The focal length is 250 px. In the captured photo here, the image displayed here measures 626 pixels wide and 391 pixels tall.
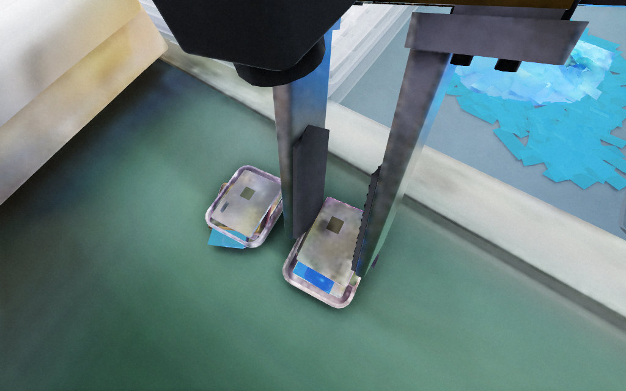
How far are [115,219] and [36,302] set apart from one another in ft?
0.190

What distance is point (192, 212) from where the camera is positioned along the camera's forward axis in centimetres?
16.0

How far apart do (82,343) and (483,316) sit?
8.13 inches

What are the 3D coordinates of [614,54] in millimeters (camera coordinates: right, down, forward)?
(228, -107, 188)

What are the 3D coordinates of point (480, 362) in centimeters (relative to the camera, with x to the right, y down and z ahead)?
(7.7, 7.7, 11.4)

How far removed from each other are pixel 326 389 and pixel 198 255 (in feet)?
0.320

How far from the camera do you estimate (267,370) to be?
0.119 metres

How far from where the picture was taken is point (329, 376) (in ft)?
0.381

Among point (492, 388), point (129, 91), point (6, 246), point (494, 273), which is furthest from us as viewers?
point (129, 91)

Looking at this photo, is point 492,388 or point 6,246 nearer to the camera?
point 492,388

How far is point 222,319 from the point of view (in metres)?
0.131

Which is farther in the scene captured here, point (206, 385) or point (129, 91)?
point (129, 91)

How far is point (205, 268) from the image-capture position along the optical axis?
0.143 meters

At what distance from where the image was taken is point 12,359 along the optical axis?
12.9 cm

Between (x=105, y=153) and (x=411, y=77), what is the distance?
22.2 centimetres

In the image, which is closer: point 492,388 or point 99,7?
point 492,388

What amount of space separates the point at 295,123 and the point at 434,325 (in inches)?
4.59

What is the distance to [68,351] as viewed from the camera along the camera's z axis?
0.129 metres

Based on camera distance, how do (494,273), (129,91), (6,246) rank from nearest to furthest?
(494,273) < (6,246) < (129,91)

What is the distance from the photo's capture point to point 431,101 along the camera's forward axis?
0.060m

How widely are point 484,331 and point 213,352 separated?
0.134 m

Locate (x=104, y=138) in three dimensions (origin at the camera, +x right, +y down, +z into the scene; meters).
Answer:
(-0.163, -0.044, 0.194)

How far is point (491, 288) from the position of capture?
128 mm
